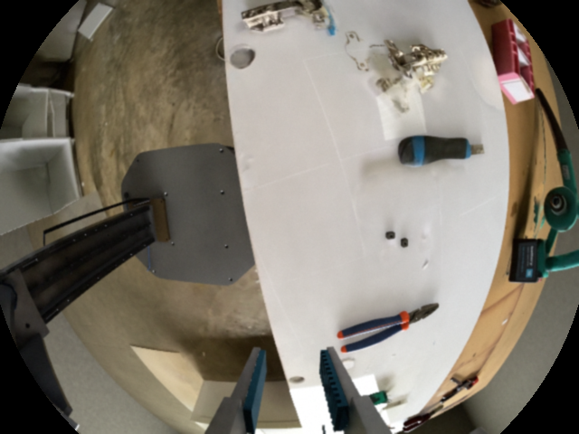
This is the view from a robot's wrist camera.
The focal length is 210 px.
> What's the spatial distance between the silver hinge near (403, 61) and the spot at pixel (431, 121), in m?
0.095 meters
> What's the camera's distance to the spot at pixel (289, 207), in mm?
263 millimeters
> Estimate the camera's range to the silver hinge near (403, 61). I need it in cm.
19.8 centimeters
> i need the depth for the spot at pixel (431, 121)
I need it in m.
0.230 meters
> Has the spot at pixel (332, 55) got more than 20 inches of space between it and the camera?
no
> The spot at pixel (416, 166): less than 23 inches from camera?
yes
